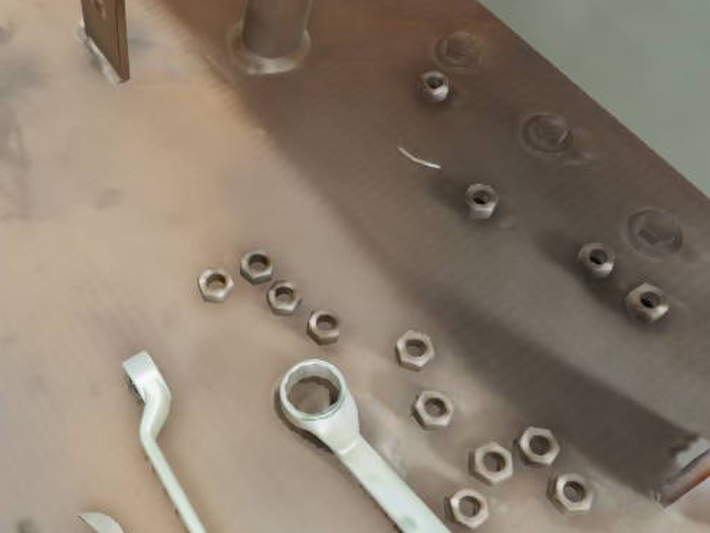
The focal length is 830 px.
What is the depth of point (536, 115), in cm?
41.0
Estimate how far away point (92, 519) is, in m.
0.31
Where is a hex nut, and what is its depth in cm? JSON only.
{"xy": [558, 487], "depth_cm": 31.3}
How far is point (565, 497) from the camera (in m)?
0.31
